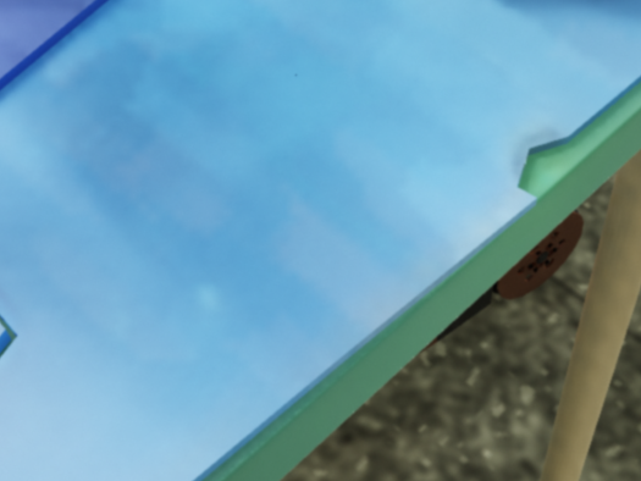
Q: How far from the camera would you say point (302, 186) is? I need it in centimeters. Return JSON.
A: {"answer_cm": 28.3}
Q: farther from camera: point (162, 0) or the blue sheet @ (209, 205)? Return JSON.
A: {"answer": "point (162, 0)"}
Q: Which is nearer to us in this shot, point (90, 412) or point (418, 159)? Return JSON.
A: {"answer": "point (90, 412)"}
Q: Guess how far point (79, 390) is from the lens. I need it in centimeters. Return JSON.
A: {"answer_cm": 25.1}
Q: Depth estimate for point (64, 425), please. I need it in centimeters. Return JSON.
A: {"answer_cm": 24.6}
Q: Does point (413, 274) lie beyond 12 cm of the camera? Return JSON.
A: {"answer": true}
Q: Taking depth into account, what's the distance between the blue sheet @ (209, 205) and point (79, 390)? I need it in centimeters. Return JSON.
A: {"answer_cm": 6.0}
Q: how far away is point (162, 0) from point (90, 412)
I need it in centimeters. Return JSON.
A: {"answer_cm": 14.2}
